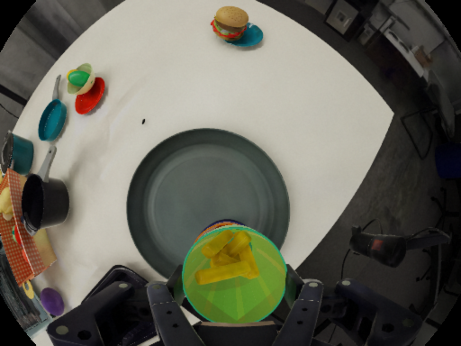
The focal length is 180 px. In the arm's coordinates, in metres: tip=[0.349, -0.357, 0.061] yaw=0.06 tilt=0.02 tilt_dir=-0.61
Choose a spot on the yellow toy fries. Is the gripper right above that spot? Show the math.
Yellow toy fries: at (254, 272)
Going straight down, the gripper lands at: (233, 272)
Error right in the picture: about 0.019 m
Error up in the picture: about -0.007 m
Picture right, in the arm's axes = (cos(yaw), sin(yaw)) = (cos(0.06), sin(0.06)) = (0.998, 0.060)
Picture up, in the arm's axes = (-sin(yaw), cos(yaw)) = (-0.060, 0.998)
Move = error right * picture right + error up * picture up = 0.019 * (0.998, 0.060) + (-0.007) * (-0.060, 0.998) = (0.019, -0.006) m
Goal = tip + move = (0.349, -0.357) + (0.019, -0.006) = (0.368, -0.363) m
Distance to move = sqrt(0.019^2 + (-0.006)^2) = 0.01992 m
Lined up (within 0.02 m)? 0.01992 < 0.02, so yes
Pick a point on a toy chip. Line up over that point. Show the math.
Toy chip: at (239, 243)
Going straight down, the gripper lands at: (233, 272)
Error right in the picture: about 0.005 m
Error up in the picture: about 0.019 m
Picture right, in the arm's axes = (cos(yaw), sin(yaw)) = (cos(0.06), sin(0.06)) = (0.998, 0.060)
Picture up, in the arm's axes = (-sin(yaw), cos(yaw)) = (-0.060, 0.998)
Move = error right * picture right + error up * picture up = 0.005 * (0.998, 0.060) + 0.019 * (-0.060, 0.998) = (0.004, 0.019) m
Goal = tip + move = (0.349, -0.357) + (0.004, 0.019) = (0.353, -0.338) m
Distance to move = sqrt(0.004^2 + 0.019^2) = 0.019 m
Lined up before the move (within 0.02 m)? 0.019 < 0.02, so yes
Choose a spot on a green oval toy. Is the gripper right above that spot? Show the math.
Green oval toy: at (76, 78)
Going straight down, the gripper lands at: (233, 272)
Error right in the picture: about -0.325 m
Error up in the picture: about 0.291 m
Picture right, in the arm's axes = (cos(yaw), sin(yaw)) = (cos(0.06), sin(0.06)) = (0.998, 0.060)
Picture up, in the arm's axes = (-sin(yaw), cos(yaw)) = (-0.060, 0.998)
Move = error right * picture right + error up * picture up = -0.325 * (0.998, 0.060) + 0.291 * (-0.060, 0.998) = (-0.342, 0.271) m
Goal = tip + move = (0.349, -0.357) + (-0.342, 0.271) = (0.007, -0.086) m
Distance to move = sqrt((-0.342)^2 + 0.271^2) = 0.436 m
Lined up (within 0.02 m)? 0.436 >= 0.02, so no
